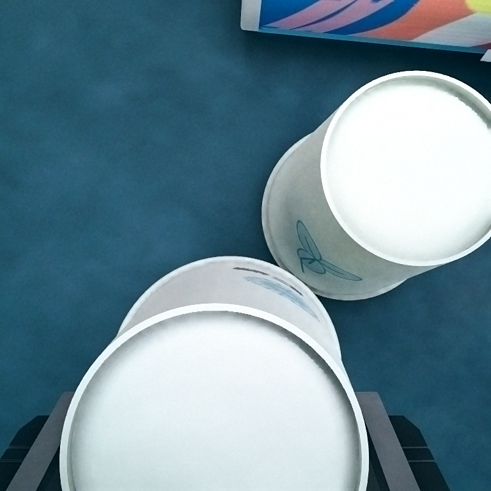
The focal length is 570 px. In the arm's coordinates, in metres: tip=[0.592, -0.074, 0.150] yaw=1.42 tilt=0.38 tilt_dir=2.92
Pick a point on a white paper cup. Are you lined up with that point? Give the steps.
White paper cup: pixel (376, 229)
Where the gripper would land: (225, 369)
Error right in the image: about 0.040 m
Error up in the image: about 0.049 m
Image right, in the arm's axes = (cos(yaw), sin(yaw)) = (cos(1.42), sin(1.42)) = (0.150, 0.989)
Image up, in the arm's axes = (-sin(yaw), cos(yaw)) = (-0.989, 0.150)
Move = error right * image right + error up * image up = 0.040 * (0.150, 0.989) + 0.049 * (-0.989, 0.150) = (-0.042, 0.047) m
New position = tip + move = (0.592, -0.074) + (-0.042, 0.047) = (0.550, -0.027) m
Length of the move = sqrt((-0.042)^2 + 0.047^2) = 0.063 m
Lined up (within 0.02 m)? 0.063 >= 0.02, so no
